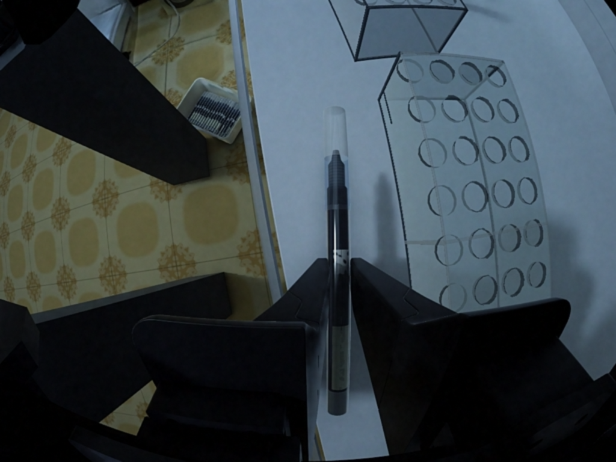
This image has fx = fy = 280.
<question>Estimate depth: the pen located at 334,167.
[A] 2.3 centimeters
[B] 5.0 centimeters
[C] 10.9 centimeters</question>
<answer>C</answer>
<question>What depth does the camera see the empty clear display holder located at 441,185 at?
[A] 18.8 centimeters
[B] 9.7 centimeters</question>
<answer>B</answer>
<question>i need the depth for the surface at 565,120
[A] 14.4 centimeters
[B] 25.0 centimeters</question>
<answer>A</answer>
